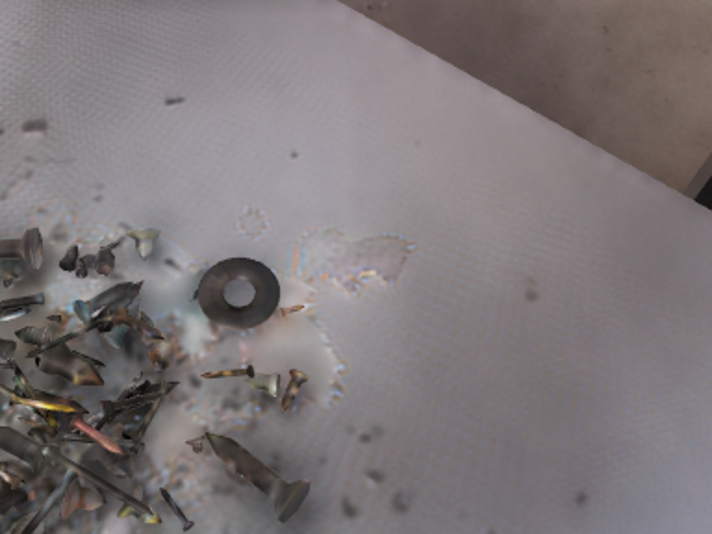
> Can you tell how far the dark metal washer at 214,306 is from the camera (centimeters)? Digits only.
21.5
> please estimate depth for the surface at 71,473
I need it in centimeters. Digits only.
18.1
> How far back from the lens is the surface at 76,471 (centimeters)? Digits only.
18.4
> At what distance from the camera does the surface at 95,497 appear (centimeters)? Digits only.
18.6
